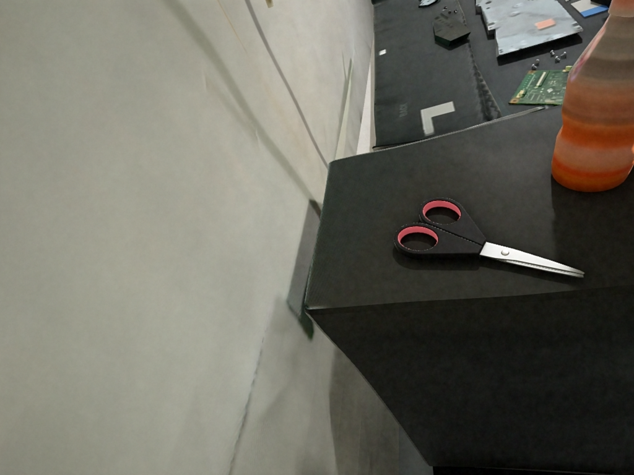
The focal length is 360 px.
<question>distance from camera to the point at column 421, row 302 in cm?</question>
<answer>24.9 cm</answer>
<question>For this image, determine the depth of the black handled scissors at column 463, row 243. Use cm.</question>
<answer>25.6 cm</answer>
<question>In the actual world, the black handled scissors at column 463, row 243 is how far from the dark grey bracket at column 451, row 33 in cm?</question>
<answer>54.4 cm</answer>
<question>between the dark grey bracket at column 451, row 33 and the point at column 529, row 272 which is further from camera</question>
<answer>The dark grey bracket at column 451, row 33</answer>
